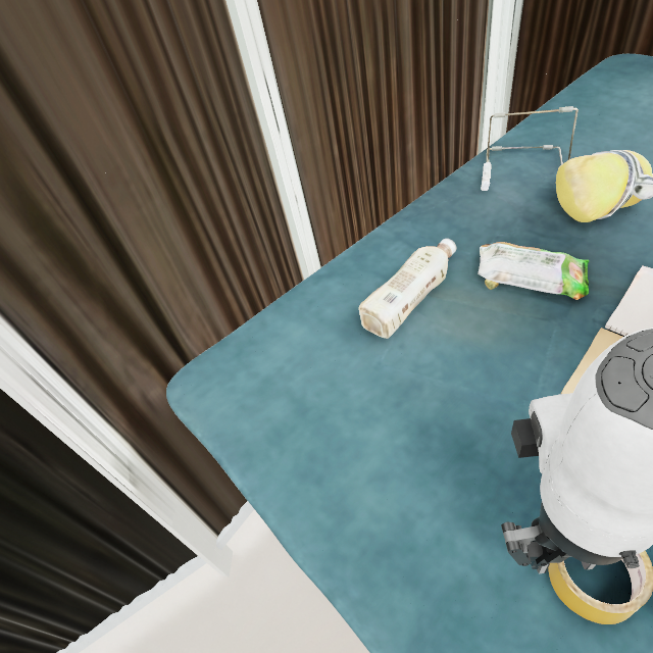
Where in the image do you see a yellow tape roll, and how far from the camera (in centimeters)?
(610, 617), 49.4 centimeters

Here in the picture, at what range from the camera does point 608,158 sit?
854 mm

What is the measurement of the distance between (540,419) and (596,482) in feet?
0.378

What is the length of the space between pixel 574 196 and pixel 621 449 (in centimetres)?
71.9

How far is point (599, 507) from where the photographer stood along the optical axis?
0.327m

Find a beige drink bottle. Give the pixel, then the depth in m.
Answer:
(396,299), 0.790 m

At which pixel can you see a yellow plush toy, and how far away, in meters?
(598, 185), 0.844 meters

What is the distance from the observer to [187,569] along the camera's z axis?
1.241m

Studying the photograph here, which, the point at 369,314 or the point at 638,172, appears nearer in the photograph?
the point at 369,314

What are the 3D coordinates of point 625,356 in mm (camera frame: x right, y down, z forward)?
(169, 17, 280)

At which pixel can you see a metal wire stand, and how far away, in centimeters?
[484,185], 101.0 centimeters

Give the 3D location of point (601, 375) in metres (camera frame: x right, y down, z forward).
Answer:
(0.158, 0.028, 0.286)

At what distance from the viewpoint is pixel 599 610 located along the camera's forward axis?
19.15 inches

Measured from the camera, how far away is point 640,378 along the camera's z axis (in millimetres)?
269

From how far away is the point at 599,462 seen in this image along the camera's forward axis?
0.954ft

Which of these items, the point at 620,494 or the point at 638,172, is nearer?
the point at 620,494

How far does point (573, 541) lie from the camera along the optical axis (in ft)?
1.230

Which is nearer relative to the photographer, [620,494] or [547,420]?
[620,494]

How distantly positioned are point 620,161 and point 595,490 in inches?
29.27

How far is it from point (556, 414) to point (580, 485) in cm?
9.8

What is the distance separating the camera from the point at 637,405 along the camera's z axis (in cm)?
26.2
